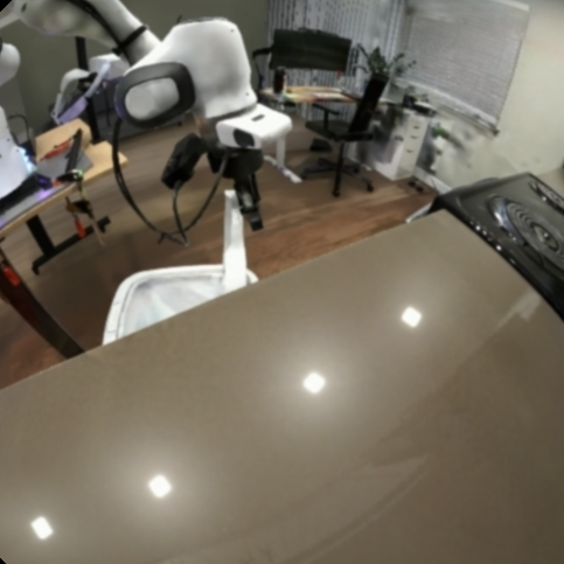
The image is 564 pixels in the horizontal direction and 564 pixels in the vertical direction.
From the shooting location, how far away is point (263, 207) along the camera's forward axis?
1.897m

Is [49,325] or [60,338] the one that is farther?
[60,338]

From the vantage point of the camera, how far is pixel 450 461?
13.0 cm

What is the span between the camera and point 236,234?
0.396 meters

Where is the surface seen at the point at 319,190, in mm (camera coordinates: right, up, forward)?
(298, 732, 2100)

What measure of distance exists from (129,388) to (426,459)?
0.205 meters

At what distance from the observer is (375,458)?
0.450 feet

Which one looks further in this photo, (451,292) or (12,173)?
(12,173)

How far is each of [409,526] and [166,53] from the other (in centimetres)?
47.4

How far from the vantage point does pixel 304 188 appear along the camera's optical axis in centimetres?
210.9

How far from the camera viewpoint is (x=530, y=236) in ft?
1.013

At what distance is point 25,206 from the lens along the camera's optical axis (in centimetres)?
45.3

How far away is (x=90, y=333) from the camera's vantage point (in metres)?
1.149

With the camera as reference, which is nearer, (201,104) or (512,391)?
(512,391)

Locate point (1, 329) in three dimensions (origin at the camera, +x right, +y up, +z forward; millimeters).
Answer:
(-1786, -295, 1065)

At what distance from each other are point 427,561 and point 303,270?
24.6 centimetres

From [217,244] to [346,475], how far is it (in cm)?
157.9

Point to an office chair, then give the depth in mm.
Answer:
(357, 125), 1696 mm
